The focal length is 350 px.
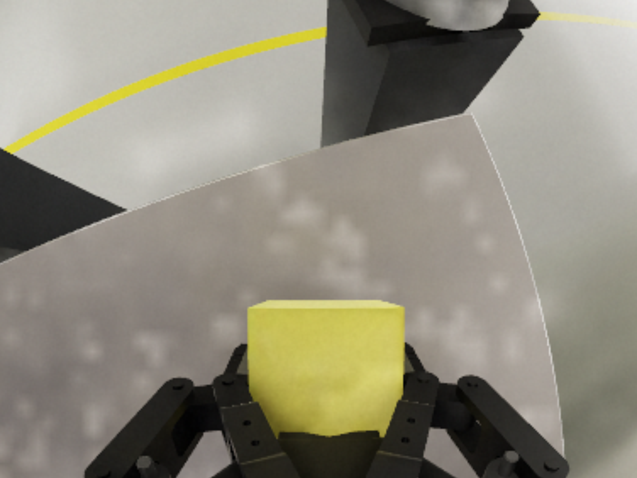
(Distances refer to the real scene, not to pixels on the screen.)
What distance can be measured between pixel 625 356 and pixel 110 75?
2.336 metres

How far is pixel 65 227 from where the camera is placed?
17.96 inches

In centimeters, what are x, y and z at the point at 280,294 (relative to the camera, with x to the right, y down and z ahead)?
(-2.3, 3.3, 20.7)

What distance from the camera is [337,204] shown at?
215 mm

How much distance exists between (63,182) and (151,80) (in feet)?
2.650

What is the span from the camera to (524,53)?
114.1cm

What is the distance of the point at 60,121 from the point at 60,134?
6.5 cm

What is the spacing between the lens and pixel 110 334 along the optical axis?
0.201m

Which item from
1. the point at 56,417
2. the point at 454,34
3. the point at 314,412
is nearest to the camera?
the point at 314,412

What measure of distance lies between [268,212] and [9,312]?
23.1 centimetres

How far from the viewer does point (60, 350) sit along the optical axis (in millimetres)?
198

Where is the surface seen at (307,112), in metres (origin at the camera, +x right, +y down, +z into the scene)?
(-0.035, -0.406, 1.077)

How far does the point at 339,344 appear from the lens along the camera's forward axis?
12.3 centimetres

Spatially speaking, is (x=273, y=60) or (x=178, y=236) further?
(x=273, y=60)

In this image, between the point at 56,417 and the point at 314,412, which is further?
the point at 56,417

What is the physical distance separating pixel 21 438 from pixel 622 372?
1703mm

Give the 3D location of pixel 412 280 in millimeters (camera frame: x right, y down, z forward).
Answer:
(58, 26, 209)

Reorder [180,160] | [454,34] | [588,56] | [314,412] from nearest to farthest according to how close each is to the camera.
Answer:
[314,412]
[454,34]
[180,160]
[588,56]

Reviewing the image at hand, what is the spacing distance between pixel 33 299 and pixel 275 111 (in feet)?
3.254

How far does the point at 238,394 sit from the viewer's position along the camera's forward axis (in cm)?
11.2

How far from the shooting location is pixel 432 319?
20.6 centimetres

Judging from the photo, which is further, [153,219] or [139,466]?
[153,219]

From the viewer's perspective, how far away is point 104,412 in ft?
0.632
